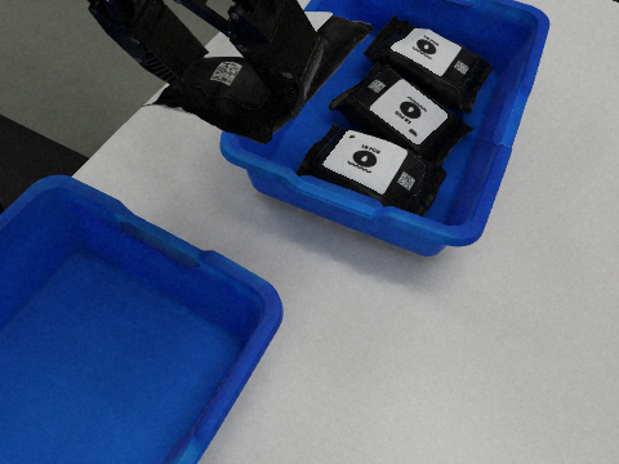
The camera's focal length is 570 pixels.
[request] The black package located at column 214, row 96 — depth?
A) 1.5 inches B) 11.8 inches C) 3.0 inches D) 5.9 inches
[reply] B
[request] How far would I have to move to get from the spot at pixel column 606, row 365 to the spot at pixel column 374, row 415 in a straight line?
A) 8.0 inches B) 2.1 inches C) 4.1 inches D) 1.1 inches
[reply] A
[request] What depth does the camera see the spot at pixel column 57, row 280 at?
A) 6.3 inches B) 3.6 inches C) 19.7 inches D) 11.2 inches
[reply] C
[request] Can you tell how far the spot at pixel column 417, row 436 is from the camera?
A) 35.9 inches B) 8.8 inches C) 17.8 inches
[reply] C
